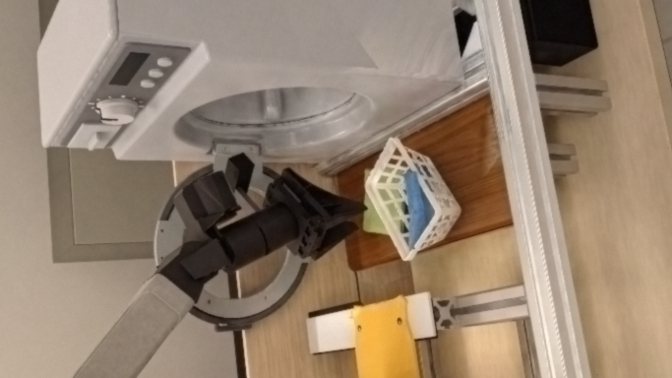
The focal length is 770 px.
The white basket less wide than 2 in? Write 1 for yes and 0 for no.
0
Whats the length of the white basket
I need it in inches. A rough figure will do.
6
